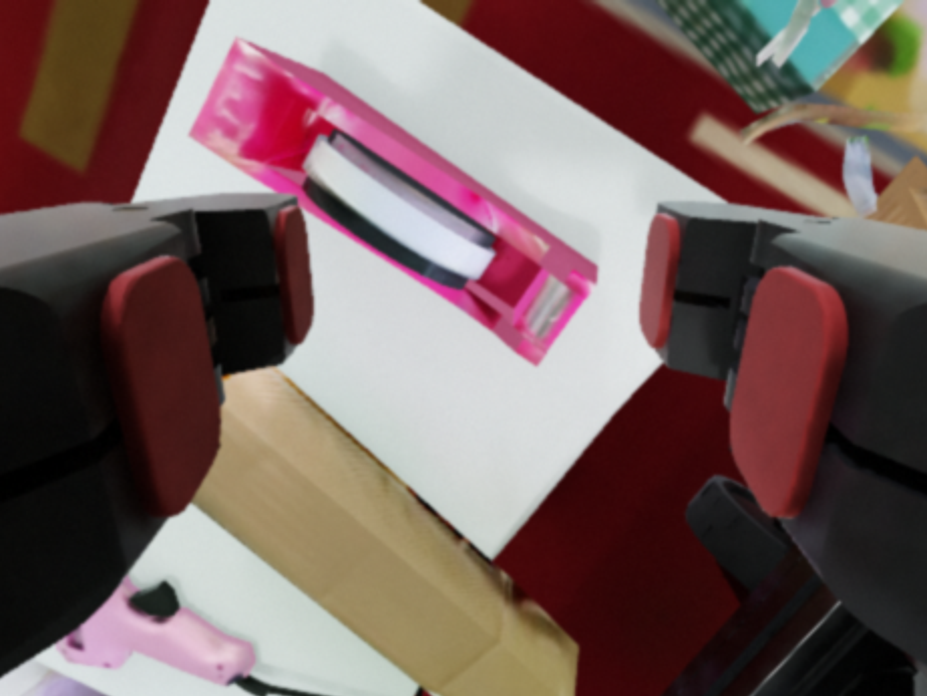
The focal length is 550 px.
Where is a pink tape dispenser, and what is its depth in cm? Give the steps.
Location: (459, 228)
Edges: (215, 77), (572, 314)
Apparent span = sqrt((572 - 215)^2 + (314 - 77)^2) = 429 px
Physical span: about 16.8 cm
Distance from the camera = focal length * physical span / apparent span = 550 * 16.8 / 429 = 21.5 cm
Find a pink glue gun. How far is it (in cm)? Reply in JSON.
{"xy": [222, 662], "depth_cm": 36.4}
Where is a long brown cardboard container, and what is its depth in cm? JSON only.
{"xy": [324, 528], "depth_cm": 30.4}
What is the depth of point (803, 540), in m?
0.074
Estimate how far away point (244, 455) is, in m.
0.293
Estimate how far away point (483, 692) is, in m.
0.332
